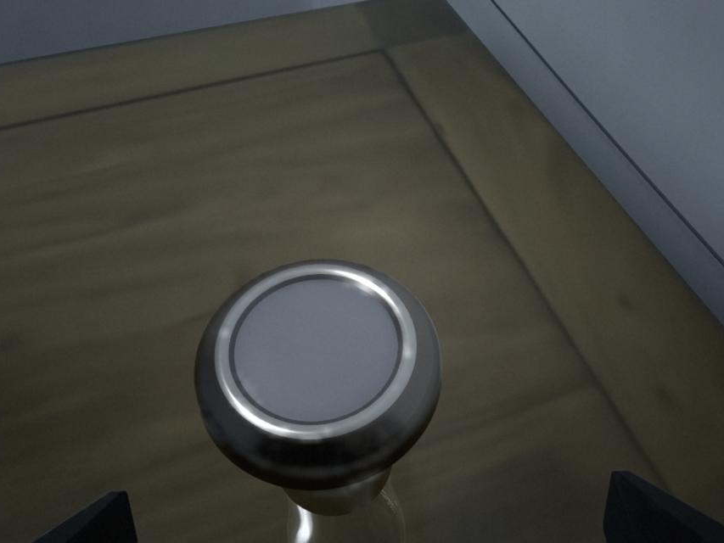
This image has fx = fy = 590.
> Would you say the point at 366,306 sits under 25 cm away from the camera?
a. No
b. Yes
b
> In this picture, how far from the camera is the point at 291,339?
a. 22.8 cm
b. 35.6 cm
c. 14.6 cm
c
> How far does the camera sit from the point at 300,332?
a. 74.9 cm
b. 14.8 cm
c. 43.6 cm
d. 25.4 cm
b
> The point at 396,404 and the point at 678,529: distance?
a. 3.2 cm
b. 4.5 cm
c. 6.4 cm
c
